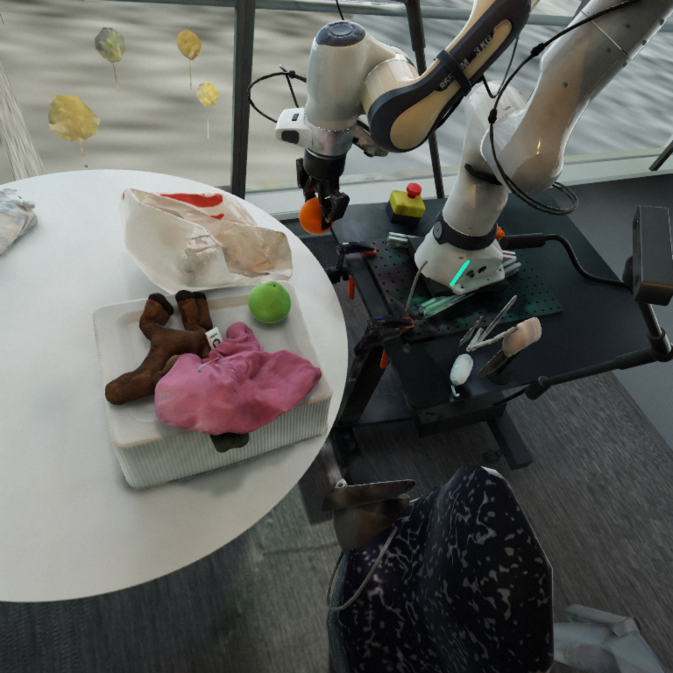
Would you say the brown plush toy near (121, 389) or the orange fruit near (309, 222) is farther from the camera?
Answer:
the orange fruit
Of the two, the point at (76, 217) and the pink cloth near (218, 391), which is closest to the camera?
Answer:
the pink cloth near (218, 391)
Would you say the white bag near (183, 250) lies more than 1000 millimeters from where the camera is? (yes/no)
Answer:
no
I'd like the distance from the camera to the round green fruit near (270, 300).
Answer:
829 millimeters
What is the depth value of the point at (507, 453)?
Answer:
1793 millimeters
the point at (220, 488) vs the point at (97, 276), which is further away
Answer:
the point at (97, 276)
